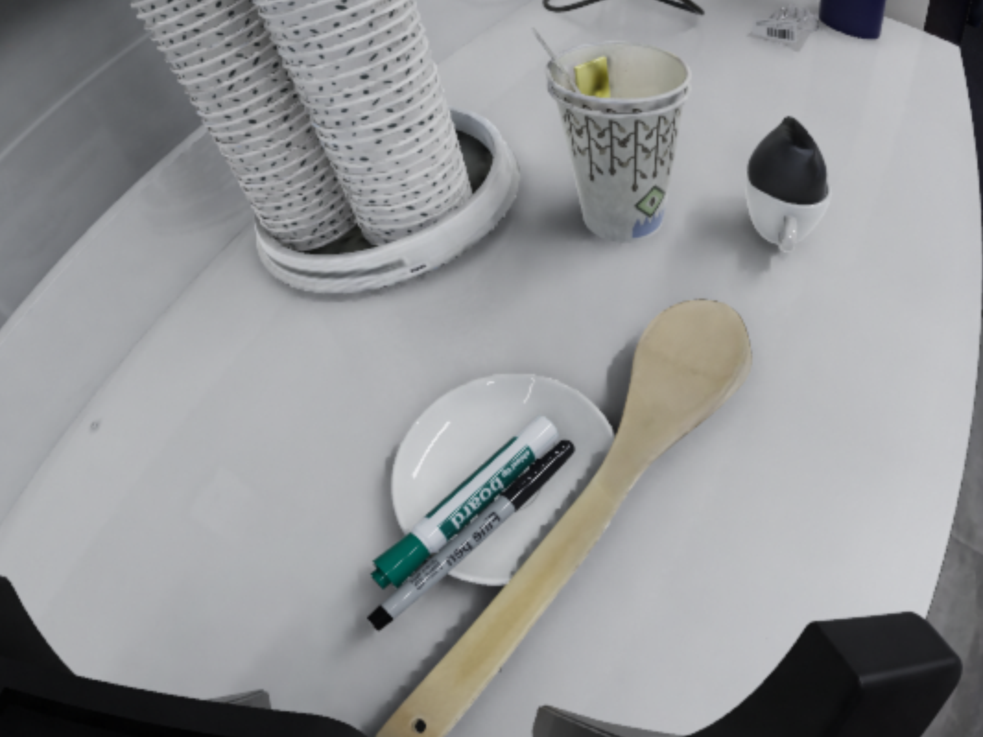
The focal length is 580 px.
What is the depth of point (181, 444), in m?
0.388
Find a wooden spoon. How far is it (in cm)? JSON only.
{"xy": [716, 347], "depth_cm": 29.1}
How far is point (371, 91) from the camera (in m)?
0.294
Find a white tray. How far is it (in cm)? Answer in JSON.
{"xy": [355, 273], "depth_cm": 39.6}
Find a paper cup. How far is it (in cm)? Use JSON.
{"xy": [646, 120], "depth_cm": 27.6}
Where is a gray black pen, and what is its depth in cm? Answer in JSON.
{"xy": [460, 548], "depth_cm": 27.4}
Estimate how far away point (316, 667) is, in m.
0.292
